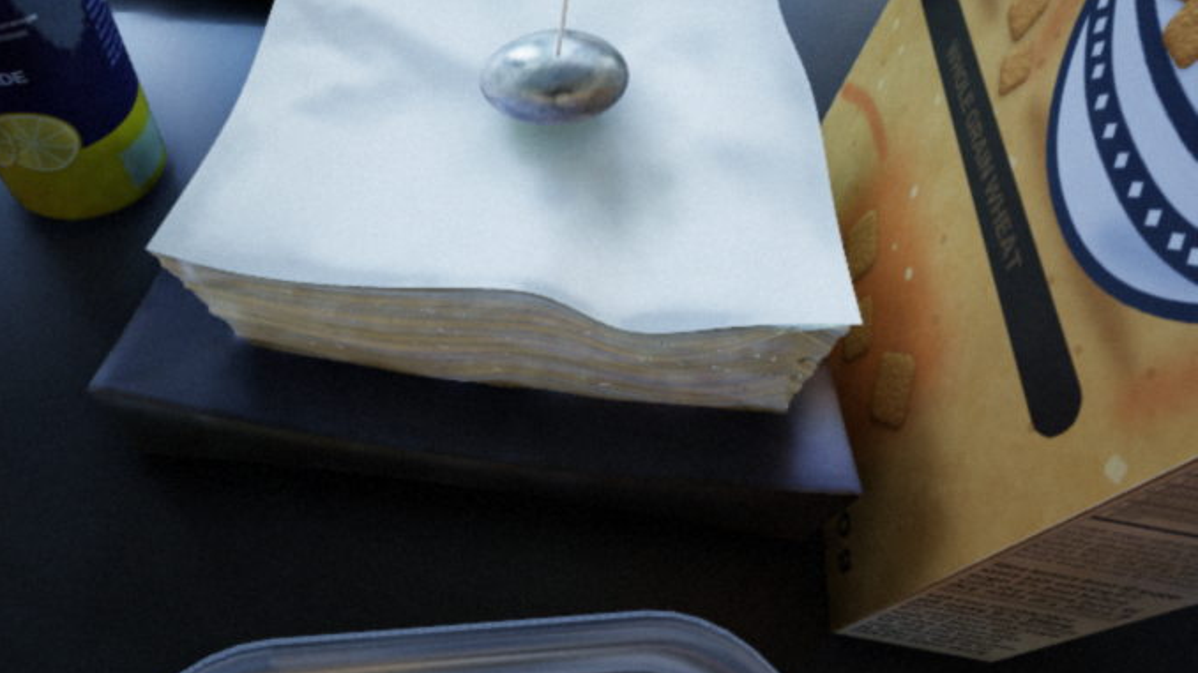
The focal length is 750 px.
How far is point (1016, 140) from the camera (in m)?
0.174
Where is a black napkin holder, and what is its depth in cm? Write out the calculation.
Location: (241, 389)
Opposite edges: (109, 355), (851, 453)
Apparent size = √((851 − 109)² + (453 − 355)²) = 748 px
Physical size ≈ 20.9 cm
Distance from the camera = focal length × physical size / apparent size = 750 × 20.9 / 748 = 21.0 cm
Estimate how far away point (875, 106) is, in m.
0.257
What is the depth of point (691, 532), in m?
0.235
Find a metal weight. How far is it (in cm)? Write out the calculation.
Location: (541, 87)
Opposite edges: (480, 76), (628, 76)
Apparent size = 628 − 480 = 148 px
Physical size ≈ 4.1 cm
Distance from the camera = focal length × physical size / apparent size = 750 × 4.1 / 148 = 20.8 cm
